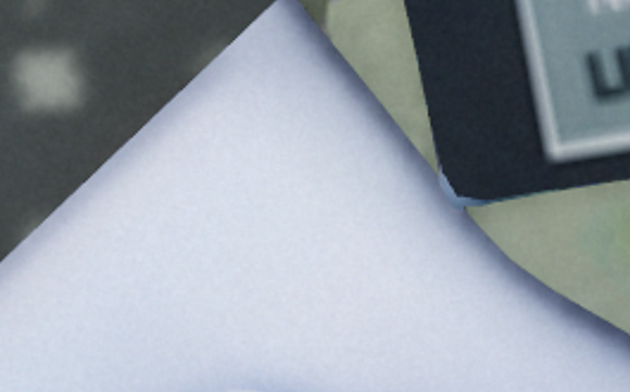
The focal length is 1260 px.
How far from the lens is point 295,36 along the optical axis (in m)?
0.325

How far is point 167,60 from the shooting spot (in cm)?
91.7

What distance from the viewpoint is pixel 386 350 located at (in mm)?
288

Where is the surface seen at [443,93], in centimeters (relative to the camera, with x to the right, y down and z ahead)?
(3.1, -2.4, 29.7)

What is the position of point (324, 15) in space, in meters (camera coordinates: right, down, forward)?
(0.002, -0.045, 0.315)

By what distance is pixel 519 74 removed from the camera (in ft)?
0.972

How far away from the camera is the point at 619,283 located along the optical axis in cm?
27.8

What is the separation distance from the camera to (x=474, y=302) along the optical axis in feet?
0.957

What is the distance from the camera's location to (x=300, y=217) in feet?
0.995

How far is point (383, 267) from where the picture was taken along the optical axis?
0.297 meters

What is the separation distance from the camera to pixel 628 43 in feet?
0.970

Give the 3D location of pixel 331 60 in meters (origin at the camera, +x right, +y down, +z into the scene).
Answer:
(0.004, -0.035, 0.321)
